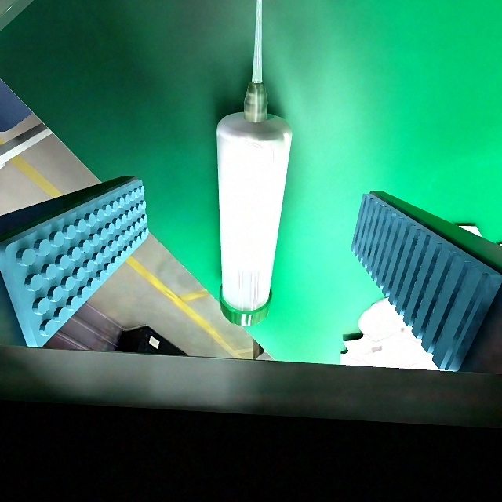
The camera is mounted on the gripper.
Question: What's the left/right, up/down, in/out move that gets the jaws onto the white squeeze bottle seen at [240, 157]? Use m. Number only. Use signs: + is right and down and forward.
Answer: -0.007, -0.015, 0.049

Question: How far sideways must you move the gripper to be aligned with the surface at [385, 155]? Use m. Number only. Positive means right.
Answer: 0.090

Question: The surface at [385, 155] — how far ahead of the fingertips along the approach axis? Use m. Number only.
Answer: 0.095

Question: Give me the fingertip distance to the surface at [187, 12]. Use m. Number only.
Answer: 0.115

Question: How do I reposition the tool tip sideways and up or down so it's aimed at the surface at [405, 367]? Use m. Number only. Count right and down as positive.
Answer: 0.208, 0.273

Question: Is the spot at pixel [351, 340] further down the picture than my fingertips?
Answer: Yes.

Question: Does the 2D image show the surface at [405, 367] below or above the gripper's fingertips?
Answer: Below.

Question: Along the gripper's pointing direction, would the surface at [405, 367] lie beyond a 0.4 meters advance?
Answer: No.

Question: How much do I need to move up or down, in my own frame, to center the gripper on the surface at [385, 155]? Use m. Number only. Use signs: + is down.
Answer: -0.011

